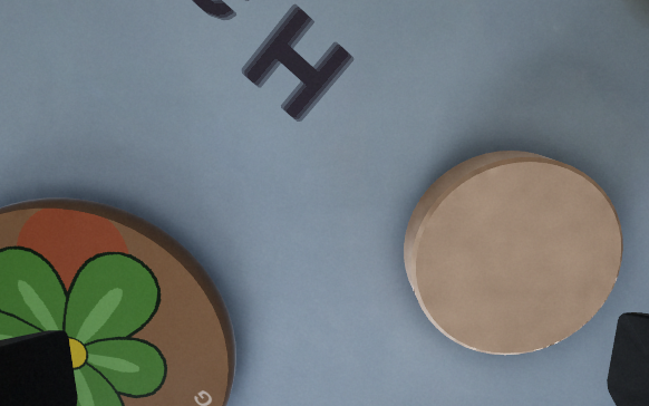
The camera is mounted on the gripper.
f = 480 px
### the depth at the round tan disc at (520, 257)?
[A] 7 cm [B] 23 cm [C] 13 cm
C

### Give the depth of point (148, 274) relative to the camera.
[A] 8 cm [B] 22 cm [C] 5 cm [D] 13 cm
D

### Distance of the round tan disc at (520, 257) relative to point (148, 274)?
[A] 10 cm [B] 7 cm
A

